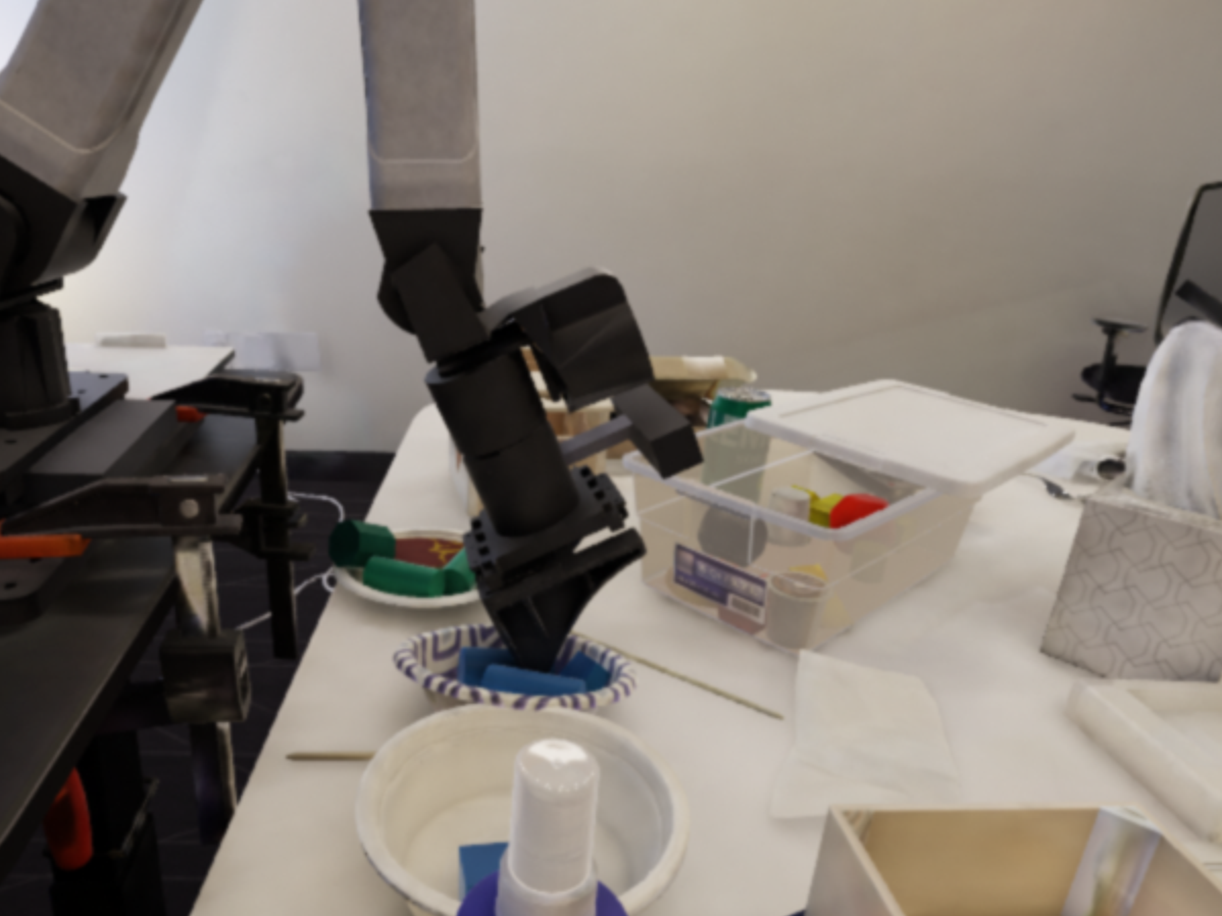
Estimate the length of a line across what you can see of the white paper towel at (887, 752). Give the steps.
Real span ≈ 9.6 cm
Endpoints: (795, 734), (954, 765)
Apparent span = √((954 - 795)² + (765 - 734)²) = 162 px
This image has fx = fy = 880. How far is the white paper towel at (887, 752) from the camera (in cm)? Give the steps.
Distance = focal length × real span / apparent span = 880 × 9.6 / 162 = 52.1 cm
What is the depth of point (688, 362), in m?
1.049
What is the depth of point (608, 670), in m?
0.567
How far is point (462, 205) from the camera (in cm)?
43.8
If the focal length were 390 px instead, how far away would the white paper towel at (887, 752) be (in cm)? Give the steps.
Distance = focal length × real span / apparent span = 390 × 9.6 / 162 = 23.1 cm
